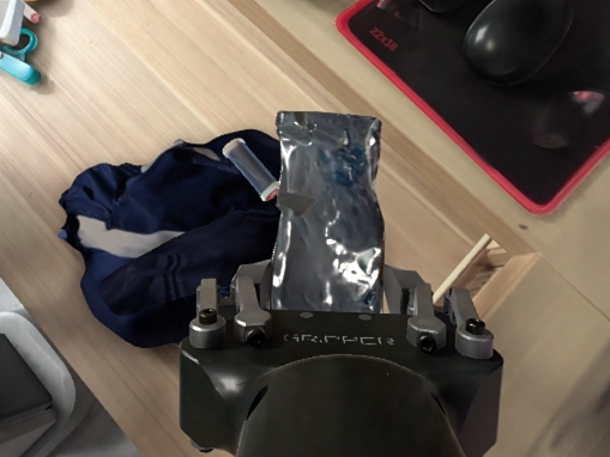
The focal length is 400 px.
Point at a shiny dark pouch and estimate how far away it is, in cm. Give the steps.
Position in the image: (333, 260)
Edges: (280, 209), (382, 213)
Span in the image = √((382 - 280)² + (213 - 209)²) = 102 px
Real span ≈ 5.7 cm
Distance from the camera = focal length × real span / span in the image = 400 × 5.7 / 102 = 22.4 cm
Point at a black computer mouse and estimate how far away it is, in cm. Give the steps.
Position in the image: (502, 59)
Edges: (488, 4), (545, 62)
Span in the image = √((545 - 488)² + (62 - 4)²) = 81 px
Real span ≈ 5.8 cm
Distance from the camera = focal length × real span / span in the image = 400 × 5.8 / 81 = 28.6 cm
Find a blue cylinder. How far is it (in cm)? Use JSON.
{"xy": [236, 154], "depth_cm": 33.4}
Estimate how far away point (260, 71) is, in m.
0.400
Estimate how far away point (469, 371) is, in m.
0.106
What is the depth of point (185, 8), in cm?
42.0
